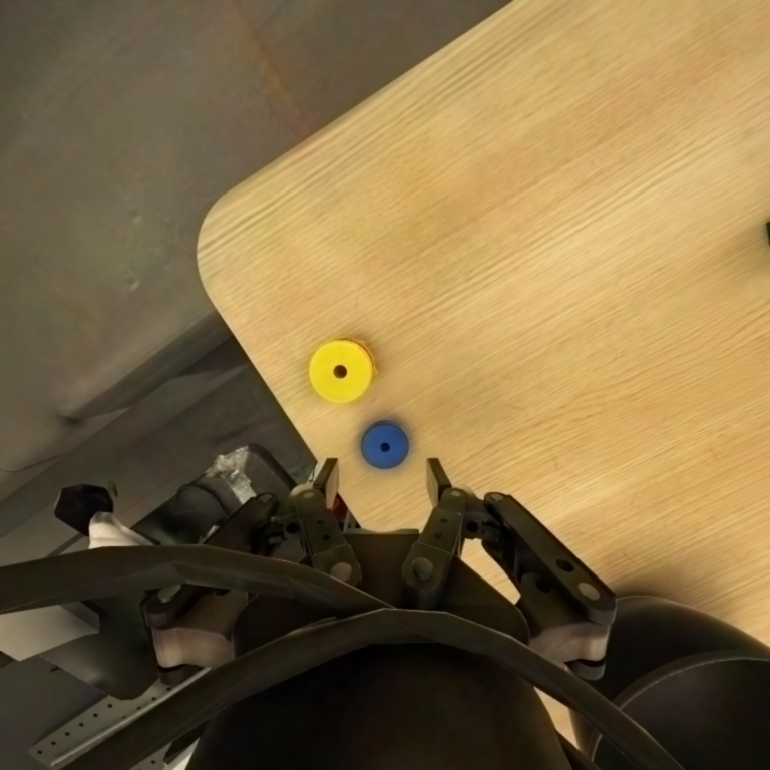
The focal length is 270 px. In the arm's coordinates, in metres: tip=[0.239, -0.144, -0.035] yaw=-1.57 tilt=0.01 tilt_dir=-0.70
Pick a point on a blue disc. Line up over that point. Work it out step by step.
Blue disc: at (372, 437)
Where the gripper would land: (382, 453)
Offset right in the picture ≈ -0.008 m
Offset up in the picture ≈ 0.013 m
Picture right, in the arm's axes = (cos(yaw), sin(yaw)) = (cos(-1.57), sin(-1.57)) = (0.001, -1.000)
Picture up, in the arm's axes = (-sin(yaw), cos(yaw)) = (1.000, 0.001)
Move = offset right · picture right + offset up · picture up = -0.008 · (0.001, -1.000) + 0.013 · (1.000, 0.001) = (0.013, 0.008) m
Goal = tip + move = (0.239, -0.144) + (0.013, 0.008) = (0.252, -0.136) m
Length of the move = √(0.013² + 0.008²) = 0.015 m
Lined up before moving (within 0.02 m)? 0.015 < 0.02, so yes
